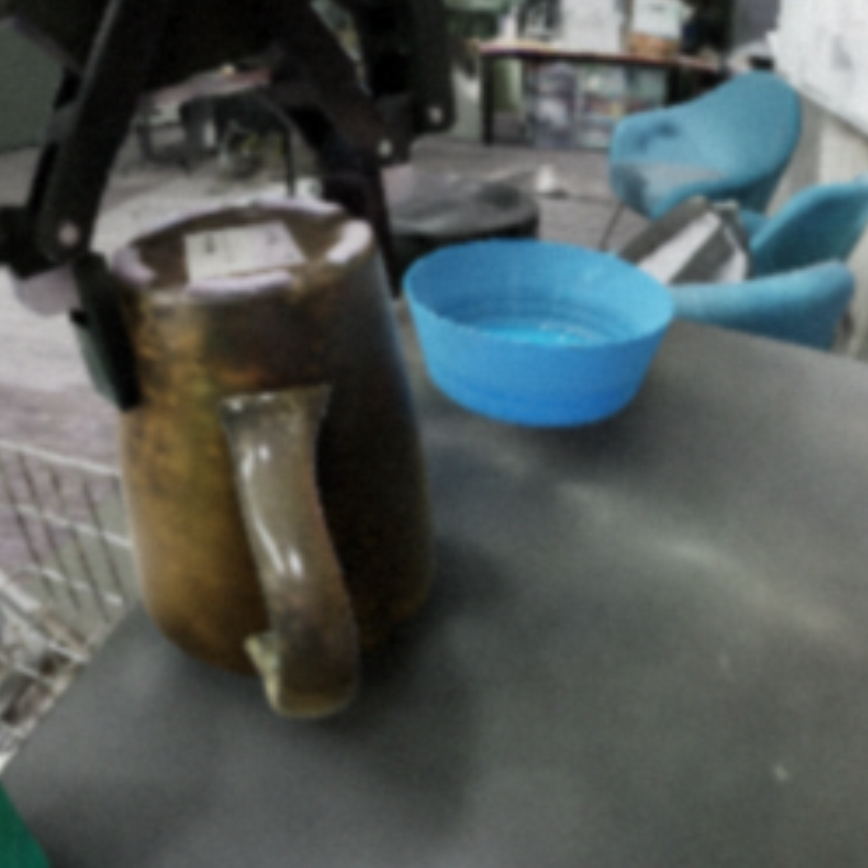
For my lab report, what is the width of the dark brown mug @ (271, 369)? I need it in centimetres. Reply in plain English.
The true width of the dark brown mug @ (271, 369) is 7.9cm.

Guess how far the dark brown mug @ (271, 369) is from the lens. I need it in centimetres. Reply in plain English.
The distance from the camera to the dark brown mug @ (271, 369) comes out to 15.2cm.

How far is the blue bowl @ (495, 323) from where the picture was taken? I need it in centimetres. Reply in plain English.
The z-distance from the camera to the blue bowl @ (495, 323) is 36.7cm.

